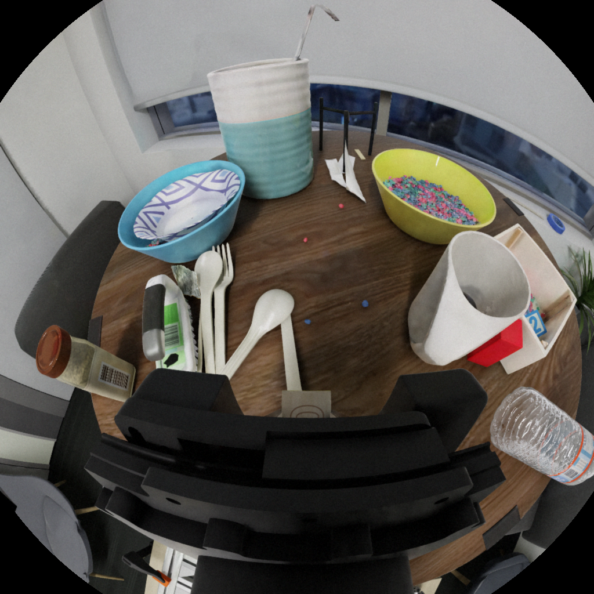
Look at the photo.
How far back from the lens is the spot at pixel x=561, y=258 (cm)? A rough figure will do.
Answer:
62 cm.
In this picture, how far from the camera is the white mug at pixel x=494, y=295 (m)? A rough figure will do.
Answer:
0.17 m.
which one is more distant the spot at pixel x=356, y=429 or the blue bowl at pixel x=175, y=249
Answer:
The blue bowl at pixel x=175, y=249.
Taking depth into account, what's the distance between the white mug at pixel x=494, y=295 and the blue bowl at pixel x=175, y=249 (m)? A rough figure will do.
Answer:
0.32 m.
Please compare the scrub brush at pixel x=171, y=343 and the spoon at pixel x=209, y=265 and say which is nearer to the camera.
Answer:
The scrub brush.
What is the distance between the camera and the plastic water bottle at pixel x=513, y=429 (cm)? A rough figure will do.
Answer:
12 cm.
